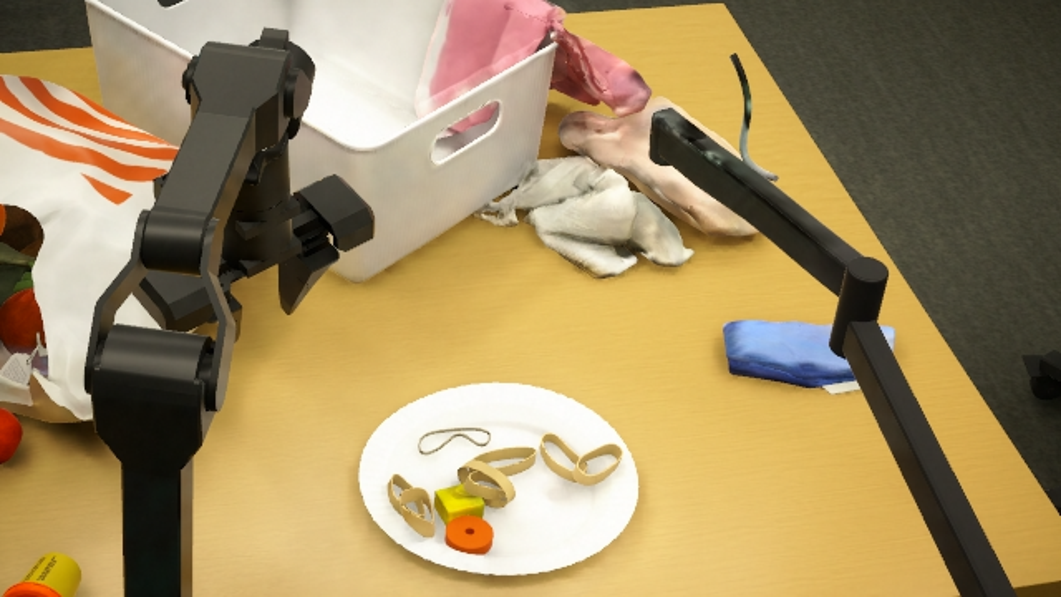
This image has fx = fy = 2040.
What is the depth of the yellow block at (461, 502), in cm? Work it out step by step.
True span: about 4.1 cm
Edges: (434, 508), (482, 499)
Span in the image = sqrt((482 - 434)^2 + (508 - 499)^2) = 49 px
Depth = focal length * true span / span in the image = 2040 * 4.1 / 49 = 170.7 cm
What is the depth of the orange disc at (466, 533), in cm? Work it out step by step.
True span: about 3.7 cm
Edges: (446, 529), (492, 539)
Span in the image = sqrt((492 - 446)^2 + (539 - 529)^2) = 47 px
Depth = focal length * true span / span in the image = 2040 * 3.7 / 47 = 160.6 cm
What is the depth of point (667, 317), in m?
1.868
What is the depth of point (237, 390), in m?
1.740
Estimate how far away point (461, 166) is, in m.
1.887
